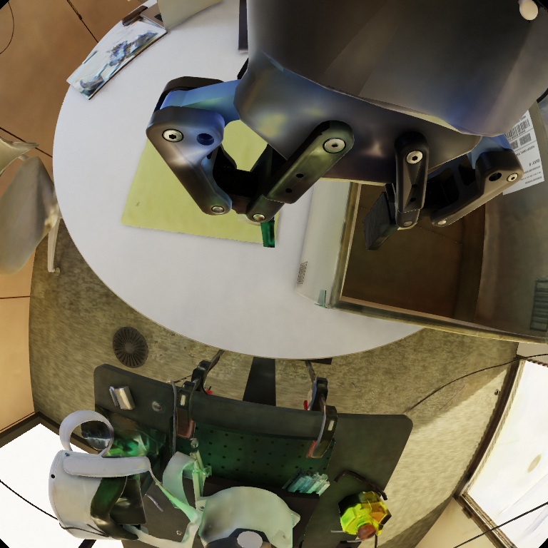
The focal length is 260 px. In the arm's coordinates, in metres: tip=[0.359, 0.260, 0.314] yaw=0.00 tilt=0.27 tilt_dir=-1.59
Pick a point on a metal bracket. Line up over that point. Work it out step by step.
Metal bracket: pixel (124, 396)
Spot straight below the gripper: (289, 263)
Offset right in the image ~ -0.282 m
Offset up in the image ~ -0.242 m
Image right, in the arm's axes = (cos(yaw), sin(yaw)) = (cos(0.00), sin(0.00)) = (1.000, 0.000)
Image up, in the arm's axes = (-sin(yaw), cos(yaw)) = (0.000, 1.000)
Move = offset right * image right + offset up * image up = -0.282 * (1.000, 0.000) + (-0.242) * (0.000, 1.000) = (-0.282, -0.242) m
Goal = tip + move = (0.359, 0.260) + (-0.282, -0.242) = (0.077, 0.018) m
Length of the move = sqrt((-0.282)**2 + (-0.242)**2) = 0.372 m
Already lined up (within 0.02 m)? 0.372 >= 0.02, so no
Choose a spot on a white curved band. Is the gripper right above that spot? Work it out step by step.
White curved band: pixel (94, 429)
Spot straight below the gripper: (289, 263)
Offset right in the image ~ -0.310 m
Offset up in the image ~ -0.281 m
Image right, in the arm's axes = (cos(yaw), sin(yaw)) = (cos(0.00), sin(0.00)) = (1.000, 0.000)
Image up, in the arm's axes = (-sin(yaw), cos(yaw)) = (0.000, 1.000)
Move = offset right * image right + offset up * image up = -0.310 * (1.000, 0.000) + (-0.281) * (0.000, 1.000) = (-0.310, -0.281) m
Goal = tip + move = (0.359, 0.260) + (-0.310, -0.281) = (0.049, -0.021) m
Length of the move = sqrt((-0.310)**2 + (-0.281)**2) = 0.418 m
Lined up (within 0.02 m)? 0.418 >= 0.02, so no
